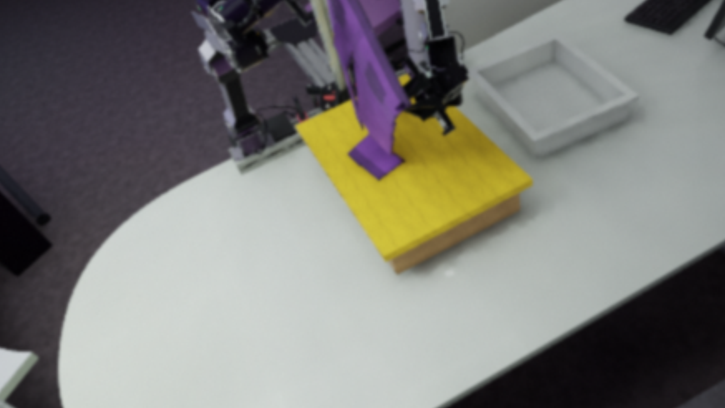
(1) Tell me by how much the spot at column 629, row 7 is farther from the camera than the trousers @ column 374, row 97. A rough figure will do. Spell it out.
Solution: Fifty-nine centimetres
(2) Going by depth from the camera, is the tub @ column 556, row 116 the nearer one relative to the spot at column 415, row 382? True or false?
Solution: False
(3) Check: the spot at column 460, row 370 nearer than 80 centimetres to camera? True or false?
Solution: False
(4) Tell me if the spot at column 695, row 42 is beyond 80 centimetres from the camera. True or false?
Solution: True
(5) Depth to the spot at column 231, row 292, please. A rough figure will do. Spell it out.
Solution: One hundred thirty-four centimetres
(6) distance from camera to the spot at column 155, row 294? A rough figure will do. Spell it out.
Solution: One hundred thirty-nine centimetres
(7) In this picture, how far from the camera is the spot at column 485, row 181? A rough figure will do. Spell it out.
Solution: One hundred twenty-six centimetres
